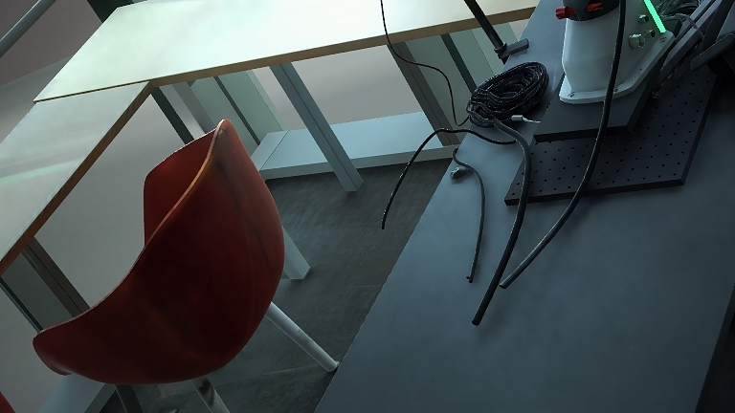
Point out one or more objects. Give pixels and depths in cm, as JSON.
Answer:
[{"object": "chair", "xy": [183, 265], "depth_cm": 283.2}, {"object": "black cable coil", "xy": [509, 79], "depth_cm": 250.8}]

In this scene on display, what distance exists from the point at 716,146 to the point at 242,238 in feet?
3.997

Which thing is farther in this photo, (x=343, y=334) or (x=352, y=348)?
(x=343, y=334)

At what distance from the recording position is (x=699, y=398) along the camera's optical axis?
5.611 ft

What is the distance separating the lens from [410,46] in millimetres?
3797

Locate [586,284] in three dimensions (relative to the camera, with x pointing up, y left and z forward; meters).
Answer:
(-0.113, -0.317, 1.983)

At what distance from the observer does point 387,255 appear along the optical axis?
3.772m

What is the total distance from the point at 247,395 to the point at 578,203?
5.410 feet

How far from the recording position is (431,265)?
7.224ft

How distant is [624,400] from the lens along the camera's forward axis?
1.768 metres

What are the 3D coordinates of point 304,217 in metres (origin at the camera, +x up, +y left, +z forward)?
(-0.033, 0.190, 4.146)

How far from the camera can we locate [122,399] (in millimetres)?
3204

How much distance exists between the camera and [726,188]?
1.999m

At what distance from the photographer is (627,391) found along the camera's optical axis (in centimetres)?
177.8

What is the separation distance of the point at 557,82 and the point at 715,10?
31.0 cm

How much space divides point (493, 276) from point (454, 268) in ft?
0.368

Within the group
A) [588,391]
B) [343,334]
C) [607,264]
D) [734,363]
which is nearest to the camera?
[588,391]

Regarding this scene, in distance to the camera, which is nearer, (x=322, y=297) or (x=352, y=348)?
(x=352, y=348)
